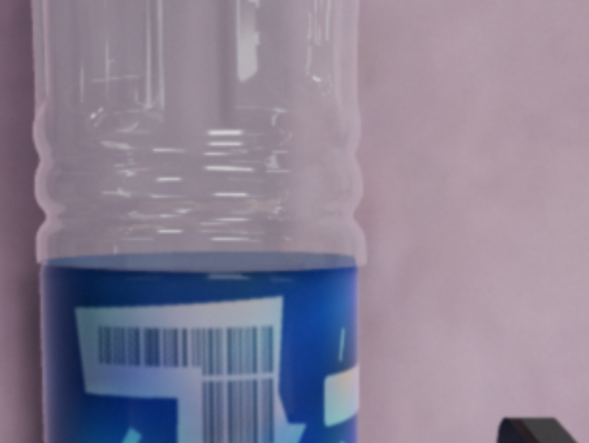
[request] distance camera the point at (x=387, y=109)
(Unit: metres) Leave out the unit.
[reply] 0.231
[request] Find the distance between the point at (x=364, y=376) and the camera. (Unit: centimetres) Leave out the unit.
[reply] 23.1
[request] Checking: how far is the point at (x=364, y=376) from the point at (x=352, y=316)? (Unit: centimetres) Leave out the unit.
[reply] 4.9
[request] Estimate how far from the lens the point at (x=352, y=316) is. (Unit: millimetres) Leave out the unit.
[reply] 186
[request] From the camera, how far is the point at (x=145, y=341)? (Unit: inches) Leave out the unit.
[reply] 6.5
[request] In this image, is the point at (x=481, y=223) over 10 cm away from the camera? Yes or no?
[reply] Yes.
